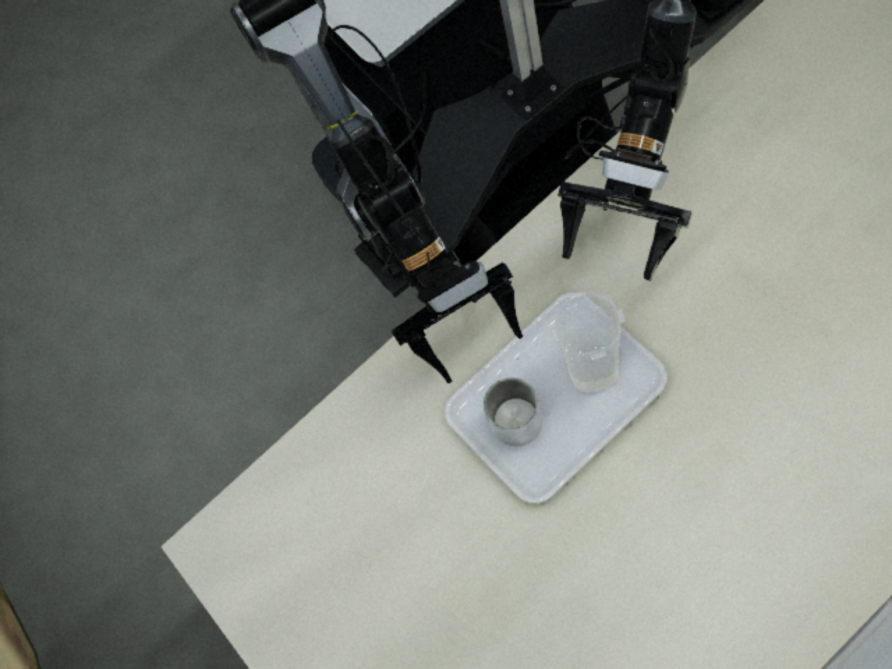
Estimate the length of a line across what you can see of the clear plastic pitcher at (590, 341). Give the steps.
Actual size: about 8.1 cm
Edge pixels: (553, 337), (620, 345)
Size in the image = sqrt((620 - 553)^2 + (345 - 337)^2) = 67 px
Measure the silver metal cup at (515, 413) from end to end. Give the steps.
Actual size: about 9.3 cm
Edge pixels: (500, 380), (528, 442)
Size in the image = sqrt((528 - 500)^2 + (442 - 380)^2) = 68 px
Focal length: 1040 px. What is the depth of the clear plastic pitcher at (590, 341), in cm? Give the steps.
Depth = focal length * actual size / size in the image = 1040 * 8.1 / 67 = 125.7 cm
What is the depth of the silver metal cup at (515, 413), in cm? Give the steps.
Depth = focal length * actual size / size in the image = 1040 * 9.3 / 68 = 142.2 cm
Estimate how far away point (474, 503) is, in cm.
136.8
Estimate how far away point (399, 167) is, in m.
1.229
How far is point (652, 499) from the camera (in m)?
1.331
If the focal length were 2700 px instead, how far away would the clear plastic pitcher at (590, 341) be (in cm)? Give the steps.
Depth = focal length * actual size / size in the image = 2700 * 8.1 / 67 = 326.4 cm
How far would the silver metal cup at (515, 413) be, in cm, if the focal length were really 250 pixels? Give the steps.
Depth = focal length * actual size / size in the image = 250 * 9.3 / 68 = 34.2 cm
